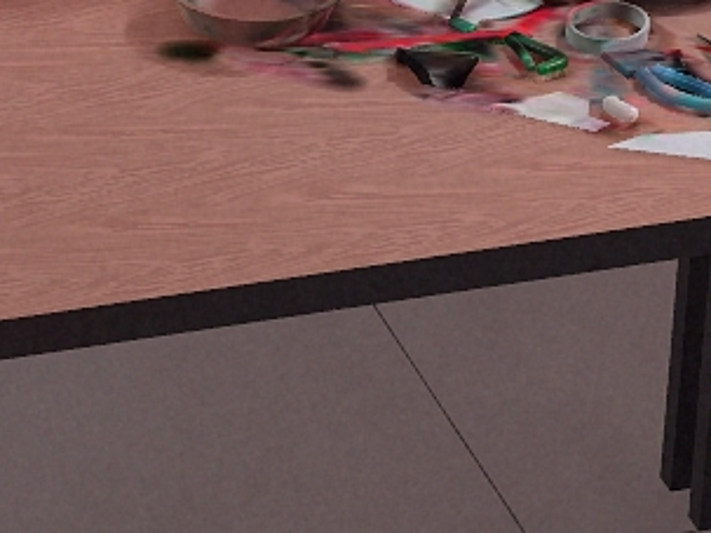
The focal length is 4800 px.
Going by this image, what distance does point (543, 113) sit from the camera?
4.316 metres

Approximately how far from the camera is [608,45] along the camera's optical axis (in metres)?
4.412

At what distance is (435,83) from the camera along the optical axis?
4335mm

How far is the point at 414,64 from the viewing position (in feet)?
14.280

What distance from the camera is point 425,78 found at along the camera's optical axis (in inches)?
170.83

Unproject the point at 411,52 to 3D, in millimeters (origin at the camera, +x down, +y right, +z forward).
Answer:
(-194, 51, 4363)

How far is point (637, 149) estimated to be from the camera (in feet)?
13.998

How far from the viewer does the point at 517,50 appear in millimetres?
4402

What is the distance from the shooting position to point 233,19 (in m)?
4.361

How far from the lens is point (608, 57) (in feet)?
14.444

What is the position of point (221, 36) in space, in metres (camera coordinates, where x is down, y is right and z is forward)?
(-0.210, -0.122, 4.393)
